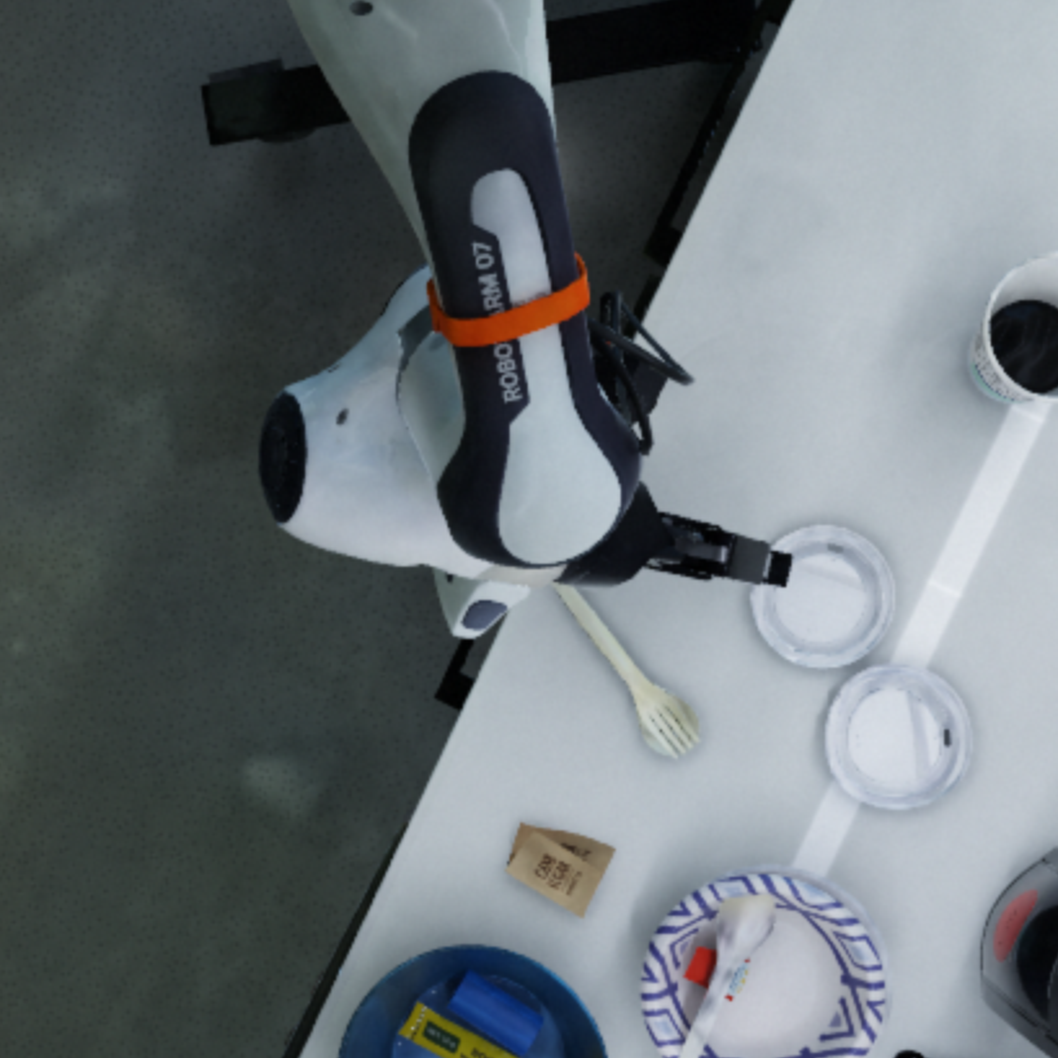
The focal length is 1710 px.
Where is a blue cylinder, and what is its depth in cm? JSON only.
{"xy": [485, 997], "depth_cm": 112.0}
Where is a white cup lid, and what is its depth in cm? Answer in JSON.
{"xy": [836, 632], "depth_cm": 113.2}
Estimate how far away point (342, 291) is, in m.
2.022
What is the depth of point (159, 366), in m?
2.038
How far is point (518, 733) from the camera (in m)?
1.149
